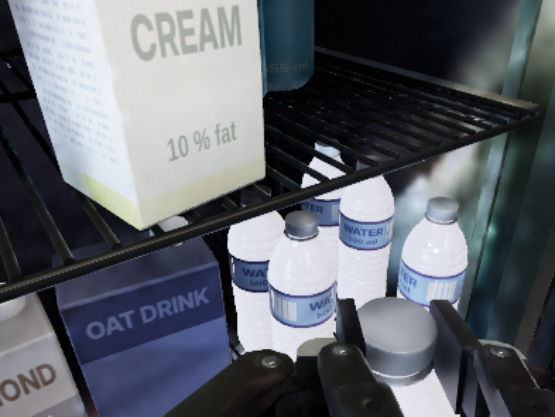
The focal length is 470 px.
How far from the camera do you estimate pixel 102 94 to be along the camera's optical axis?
0.571 ft

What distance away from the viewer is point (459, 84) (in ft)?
1.40

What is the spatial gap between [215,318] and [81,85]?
0.19 metres

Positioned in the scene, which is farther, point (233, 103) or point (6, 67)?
point (6, 67)

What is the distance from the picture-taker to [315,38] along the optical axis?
599 millimetres

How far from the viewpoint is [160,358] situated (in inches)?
12.73

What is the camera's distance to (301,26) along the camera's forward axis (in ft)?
1.17

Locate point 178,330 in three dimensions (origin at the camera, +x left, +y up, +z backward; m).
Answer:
(0.066, -0.083, -0.320)

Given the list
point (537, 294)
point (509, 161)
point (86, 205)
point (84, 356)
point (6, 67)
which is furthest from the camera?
point (6, 67)

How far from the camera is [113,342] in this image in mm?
302

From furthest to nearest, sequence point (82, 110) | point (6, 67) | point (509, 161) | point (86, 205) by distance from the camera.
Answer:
1. point (6, 67)
2. point (509, 161)
3. point (86, 205)
4. point (82, 110)

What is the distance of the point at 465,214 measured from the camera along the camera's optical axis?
1.532 feet

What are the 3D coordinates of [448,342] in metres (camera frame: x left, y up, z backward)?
(-0.052, -0.041, -0.134)

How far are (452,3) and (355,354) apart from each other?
399 mm

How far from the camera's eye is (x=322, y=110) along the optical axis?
0.34 meters

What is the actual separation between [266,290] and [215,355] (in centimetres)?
12.2

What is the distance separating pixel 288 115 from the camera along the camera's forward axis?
70.3cm

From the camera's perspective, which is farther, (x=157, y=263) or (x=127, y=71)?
(x=157, y=263)

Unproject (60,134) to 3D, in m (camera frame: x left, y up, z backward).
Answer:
(0.094, 0.032, -0.219)

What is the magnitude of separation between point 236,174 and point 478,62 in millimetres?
296

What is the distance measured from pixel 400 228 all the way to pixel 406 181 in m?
0.06

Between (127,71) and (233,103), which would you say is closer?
(127,71)

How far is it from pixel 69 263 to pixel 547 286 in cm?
44.2
